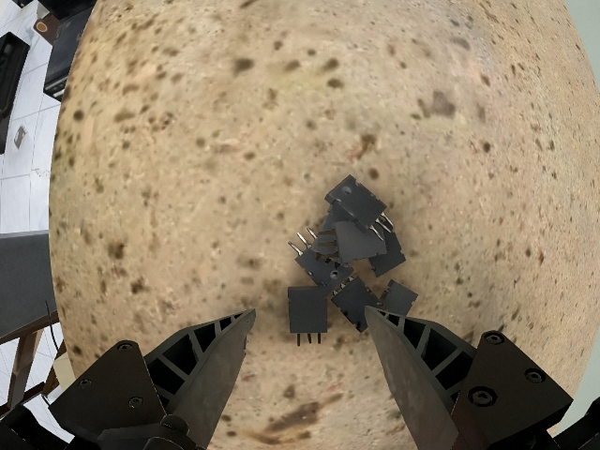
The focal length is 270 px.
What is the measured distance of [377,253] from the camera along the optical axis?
0.129 m

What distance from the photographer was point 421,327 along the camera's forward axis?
0.260 ft

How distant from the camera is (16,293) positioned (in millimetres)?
190

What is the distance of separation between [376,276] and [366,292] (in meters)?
0.010

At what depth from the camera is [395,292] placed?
137 millimetres

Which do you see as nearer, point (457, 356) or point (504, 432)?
point (504, 432)

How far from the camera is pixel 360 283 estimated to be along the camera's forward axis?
0.134 m

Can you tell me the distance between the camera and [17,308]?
188 mm

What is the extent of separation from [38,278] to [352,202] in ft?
1.356

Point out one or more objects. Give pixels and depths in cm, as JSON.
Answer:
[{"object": "dark grey transistor", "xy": [315, 320], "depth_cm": 13.0}]

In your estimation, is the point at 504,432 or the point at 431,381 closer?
the point at 504,432

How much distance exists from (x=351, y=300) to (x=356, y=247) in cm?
3.1

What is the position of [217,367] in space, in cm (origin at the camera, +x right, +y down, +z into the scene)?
(-2.5, 4.3, 6.9)

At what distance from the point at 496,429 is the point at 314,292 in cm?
10.4

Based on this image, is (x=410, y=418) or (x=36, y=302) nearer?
(x=410, y=418)

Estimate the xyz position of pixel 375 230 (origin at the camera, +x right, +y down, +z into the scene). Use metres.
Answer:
(0.036, 0.002, 0.123)

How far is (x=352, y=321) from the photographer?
13.3 centimetres

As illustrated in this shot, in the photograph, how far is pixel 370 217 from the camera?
123 millimetres
